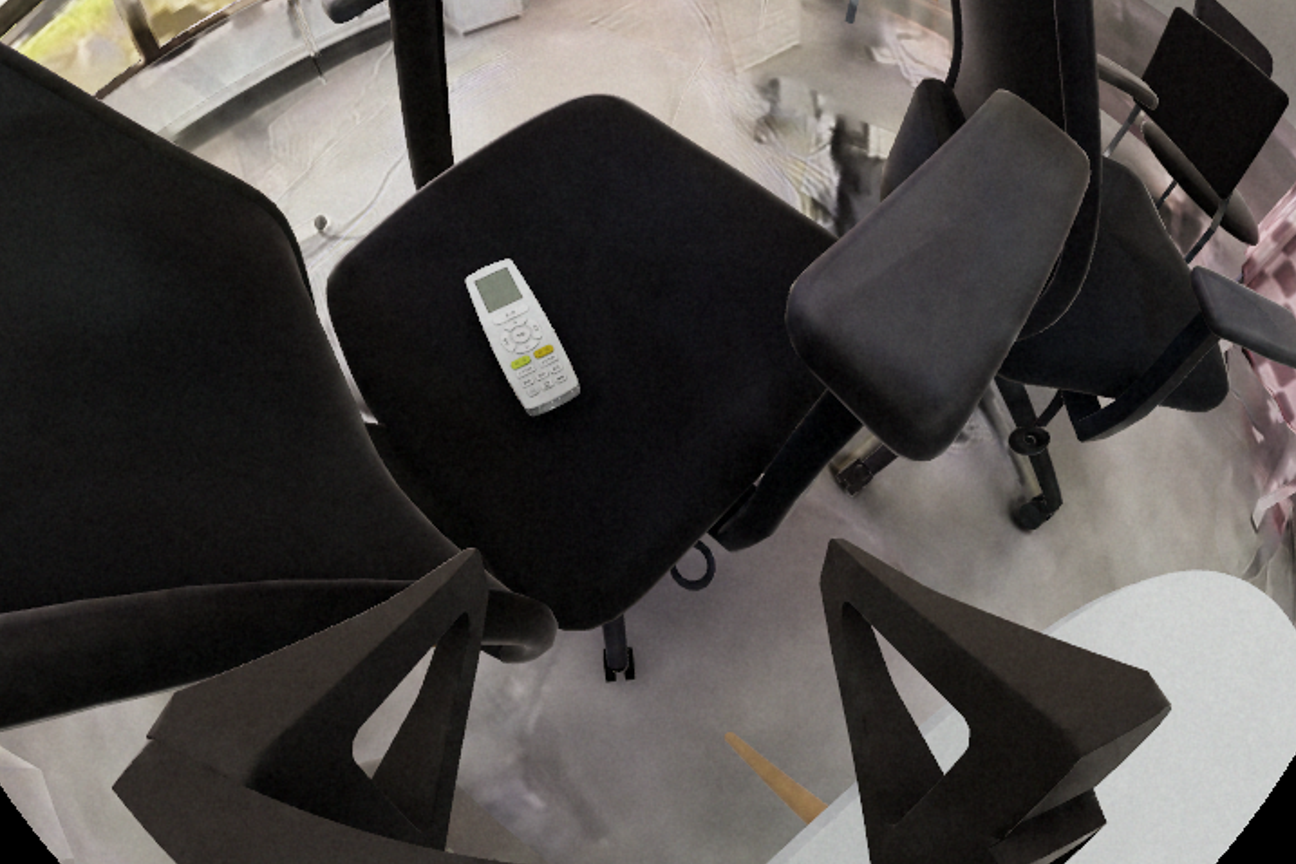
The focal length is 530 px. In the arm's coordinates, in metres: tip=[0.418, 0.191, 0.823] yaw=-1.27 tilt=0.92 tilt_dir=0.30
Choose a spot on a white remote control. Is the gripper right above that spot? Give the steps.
White remote control: at (535, 364)
Spot straight below the gripper: (647, 642)
Gap right in the picture ~ -0.087 m
Gap up in the picture ~ 0.191 m
Picture right, in the arm's axes = (cos(yaw), sin(yaw)) = (cos(-1.27), sin(-1.27)) = (0.296, -0.955)
Picture up, in the arm's axes = (-sin(yaw), cos(yaw)) = (0.955, 0.296)
Move = gap right * picture right + gap up * picture up = -0.087 * (0.296, -0.955) + 0.191 * (0.955, 0.296) = (0.157, 0.140) m
Target = tip + move = (0.418, 0.191) + (0.157, 0.140) = (0.575, 0.331) m
Length of the move = sqrt(0.157**2 + 0.140**2) = 0.210 m
Lined up (within 0.02 m)? 0.210 >= 0.02, so no
